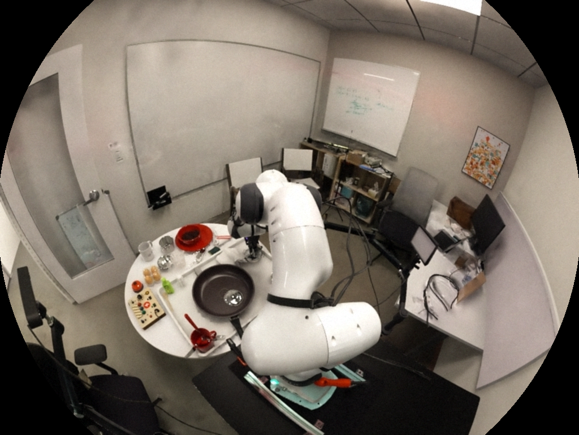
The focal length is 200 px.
Which one is more distant from the lens: the white tea towel seen at (228, 257) or the frying pan seen at (207, 294)? the white tea towel
Compute the depth of the office chair seen at (415, 196) in camera coordinates. In centimetres, please. approx. 192.1 cm
Which lies at the greater depth: the busy board seen at (139, 309) or the spot at pixel (189, 254)? the spot at pixel (189, 254)
Is the gap between the camera and the spot at pixel (171, 408) smaller than 40 cm? no
How far into the scene is the spot at pixel (215, 57), counting from the camera? In centimetres, please. approx. 135.9 cm
Say the depth of the spot at pixel (259, 341). In centimetres, please. approx. 25.2 cm
